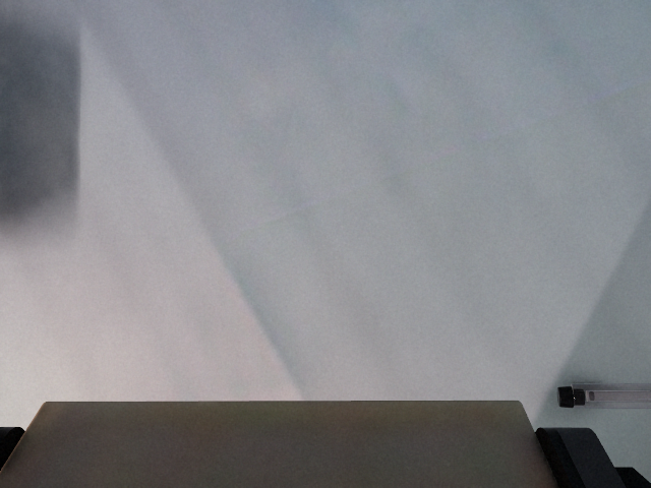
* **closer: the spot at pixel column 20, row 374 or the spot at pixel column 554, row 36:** spot at pixel column 554, row 36
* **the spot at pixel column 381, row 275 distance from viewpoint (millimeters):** 248
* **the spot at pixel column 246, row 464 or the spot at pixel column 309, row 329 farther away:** spot at pixel column 309, row 329
